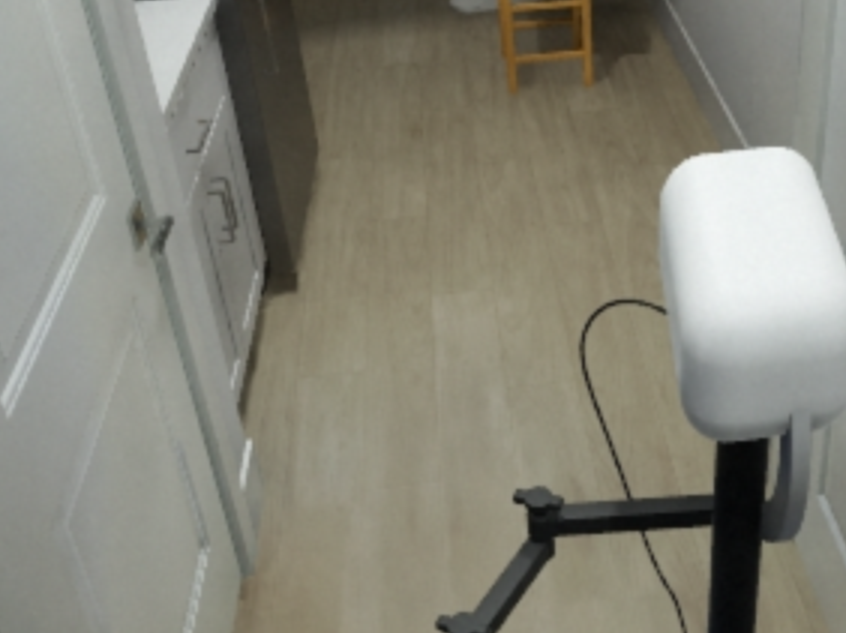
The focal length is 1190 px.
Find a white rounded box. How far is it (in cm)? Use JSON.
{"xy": [784, 355], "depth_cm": 61.6}
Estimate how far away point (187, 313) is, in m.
2.191
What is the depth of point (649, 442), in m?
2.825
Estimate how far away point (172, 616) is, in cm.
200.7
